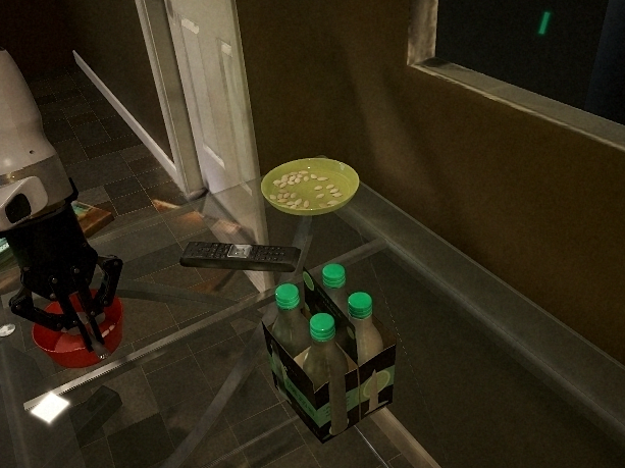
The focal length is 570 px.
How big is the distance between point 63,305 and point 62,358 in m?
0.131

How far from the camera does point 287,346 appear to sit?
0.633 metres

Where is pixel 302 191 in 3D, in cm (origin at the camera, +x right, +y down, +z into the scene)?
(-1.9, -8.2, 108.3)

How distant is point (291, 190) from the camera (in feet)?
3.573

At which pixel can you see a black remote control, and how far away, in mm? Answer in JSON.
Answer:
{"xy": [195, 258], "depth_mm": 901}

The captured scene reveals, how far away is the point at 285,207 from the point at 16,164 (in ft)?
1.654

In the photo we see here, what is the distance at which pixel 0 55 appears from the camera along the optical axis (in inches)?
21.92

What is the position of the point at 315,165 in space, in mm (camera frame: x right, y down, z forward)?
(6, -138, 1145)

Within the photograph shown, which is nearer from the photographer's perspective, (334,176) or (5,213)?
(5,213)

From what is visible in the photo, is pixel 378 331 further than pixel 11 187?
Yes

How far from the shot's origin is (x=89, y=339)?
2.201ft

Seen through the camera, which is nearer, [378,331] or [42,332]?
[378,331]

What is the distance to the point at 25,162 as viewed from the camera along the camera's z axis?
57.3 cm

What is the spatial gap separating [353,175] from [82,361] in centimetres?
58.8

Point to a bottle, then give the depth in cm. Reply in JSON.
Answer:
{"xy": [320, 370], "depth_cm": 59.0}

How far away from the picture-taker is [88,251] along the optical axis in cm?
65.3

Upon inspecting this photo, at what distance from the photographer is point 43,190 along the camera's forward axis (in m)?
0.583

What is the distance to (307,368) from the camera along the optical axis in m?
0.600

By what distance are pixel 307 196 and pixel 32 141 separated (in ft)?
1.842

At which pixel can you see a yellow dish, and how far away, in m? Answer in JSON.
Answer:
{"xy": [335, 173], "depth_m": 1.127}
